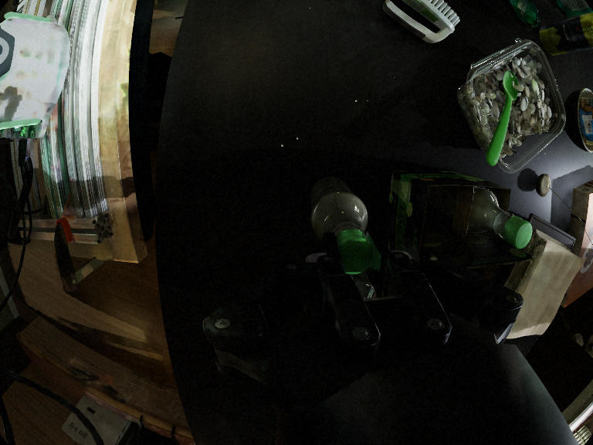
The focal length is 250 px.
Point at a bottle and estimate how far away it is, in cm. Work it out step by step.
Position in the image: (334, 205)
Endpoints: (311, 212), (361, 201)
Apparent span = √((361 - 311)² + (212 - 201)²) = 51 px
True span ≈ 4.4 cm
Depth = focal length · true span / apparent span = 250 · 4.4 / 51 = 21.6 cm
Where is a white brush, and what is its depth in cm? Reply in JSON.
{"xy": [441, 19], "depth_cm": 20.5}
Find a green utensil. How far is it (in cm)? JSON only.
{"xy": [501, 127], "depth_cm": 21.0}
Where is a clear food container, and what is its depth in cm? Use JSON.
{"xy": [526, 148], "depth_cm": 22.9}
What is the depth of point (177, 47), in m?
0.257
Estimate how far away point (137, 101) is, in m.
0.294
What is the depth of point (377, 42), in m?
0.251
